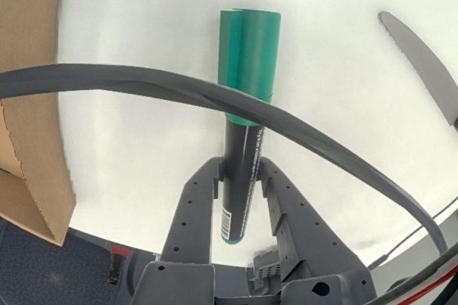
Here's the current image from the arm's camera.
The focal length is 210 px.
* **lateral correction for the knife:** Right.
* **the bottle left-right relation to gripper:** Left.
